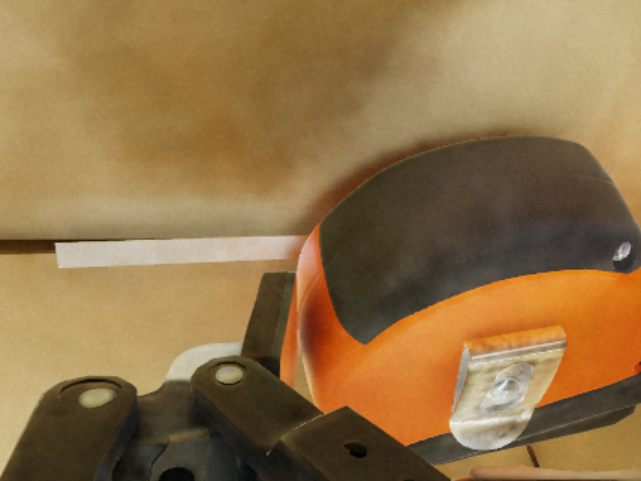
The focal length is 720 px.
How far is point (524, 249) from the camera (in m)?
0.13
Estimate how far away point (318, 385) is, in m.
0.15
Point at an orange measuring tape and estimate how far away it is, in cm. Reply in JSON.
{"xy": [544, 264], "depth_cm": 13.1}
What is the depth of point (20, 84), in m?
0.14
